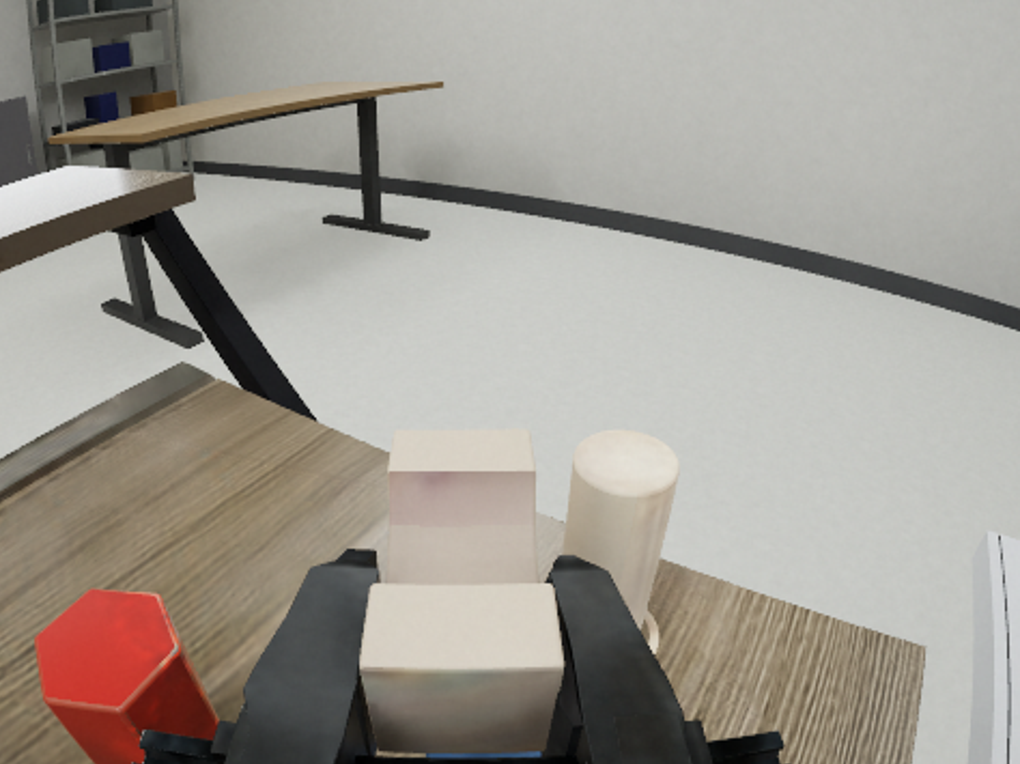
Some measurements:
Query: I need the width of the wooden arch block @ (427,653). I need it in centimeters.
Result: ~2.9 cm
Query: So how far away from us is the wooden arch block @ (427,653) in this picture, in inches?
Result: ~3.4 in
